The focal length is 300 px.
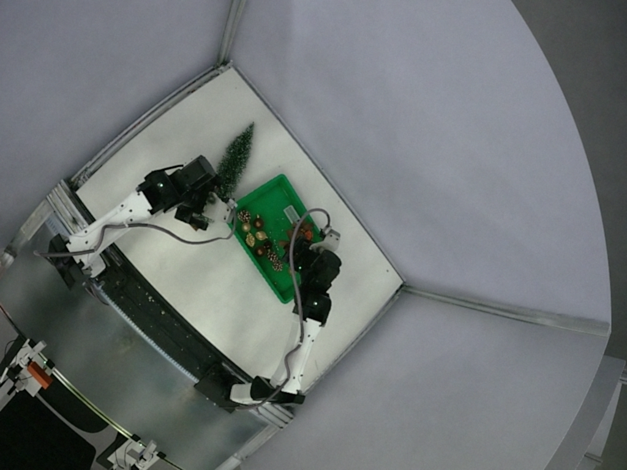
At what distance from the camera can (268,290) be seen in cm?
102.5

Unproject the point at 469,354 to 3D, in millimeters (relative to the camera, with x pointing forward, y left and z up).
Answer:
(792, -485, -369)

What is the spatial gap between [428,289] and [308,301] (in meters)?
0.692

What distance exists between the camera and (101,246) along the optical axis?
447 millimetres

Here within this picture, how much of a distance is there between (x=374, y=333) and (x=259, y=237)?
64.0 cm

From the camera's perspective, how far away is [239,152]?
0.909 m

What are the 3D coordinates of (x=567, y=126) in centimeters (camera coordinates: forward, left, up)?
(33.4, -40.3, 17.3)

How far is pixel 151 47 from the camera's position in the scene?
58.7cm

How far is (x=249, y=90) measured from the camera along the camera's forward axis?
0.980 m

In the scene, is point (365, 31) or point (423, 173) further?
point (423, 173)

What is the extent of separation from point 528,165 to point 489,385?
1.936 ft

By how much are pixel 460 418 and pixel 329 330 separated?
601 millimetres

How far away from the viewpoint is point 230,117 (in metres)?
0.959

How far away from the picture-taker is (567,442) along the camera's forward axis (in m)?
0.438

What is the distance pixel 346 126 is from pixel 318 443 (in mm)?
1047

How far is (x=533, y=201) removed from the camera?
1.611 feet

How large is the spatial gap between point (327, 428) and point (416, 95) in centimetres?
106.2

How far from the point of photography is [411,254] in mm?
1065

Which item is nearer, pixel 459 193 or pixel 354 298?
pixel 459 193

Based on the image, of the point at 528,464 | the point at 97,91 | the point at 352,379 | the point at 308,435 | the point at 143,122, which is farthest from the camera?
the point at 352,379

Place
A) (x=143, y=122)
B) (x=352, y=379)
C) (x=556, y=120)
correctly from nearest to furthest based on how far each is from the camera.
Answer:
(x=556, y=120)
(x=143, y=122)
(x=352, y=379)

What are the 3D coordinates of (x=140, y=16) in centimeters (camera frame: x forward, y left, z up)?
(44.9, 37.3, 47.0)

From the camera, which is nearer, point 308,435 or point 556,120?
point 556,120
